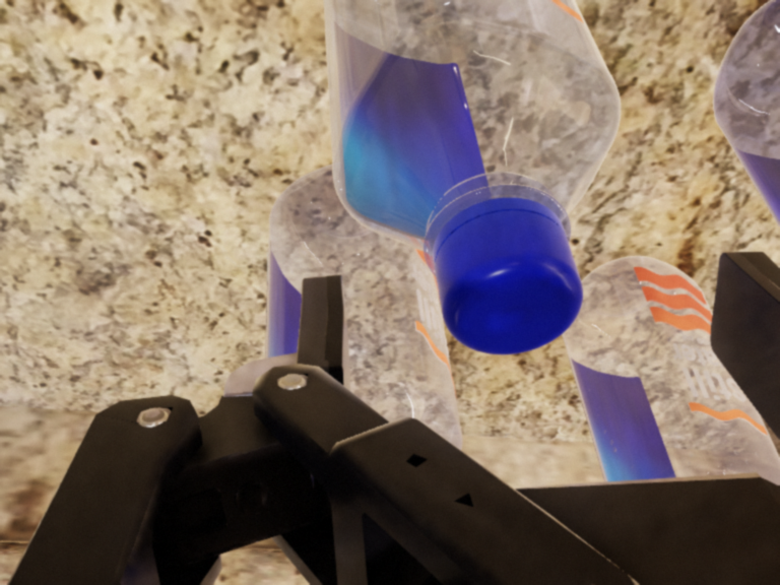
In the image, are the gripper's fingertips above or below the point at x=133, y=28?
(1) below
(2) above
1
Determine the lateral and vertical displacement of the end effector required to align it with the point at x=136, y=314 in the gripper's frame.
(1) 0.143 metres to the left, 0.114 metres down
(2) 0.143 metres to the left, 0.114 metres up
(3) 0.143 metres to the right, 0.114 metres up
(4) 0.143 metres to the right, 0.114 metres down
1
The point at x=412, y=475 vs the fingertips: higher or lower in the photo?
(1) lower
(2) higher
1
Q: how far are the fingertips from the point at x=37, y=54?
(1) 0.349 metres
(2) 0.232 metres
2
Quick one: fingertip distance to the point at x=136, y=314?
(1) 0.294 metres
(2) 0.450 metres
1
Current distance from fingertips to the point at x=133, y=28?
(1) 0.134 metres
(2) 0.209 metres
2
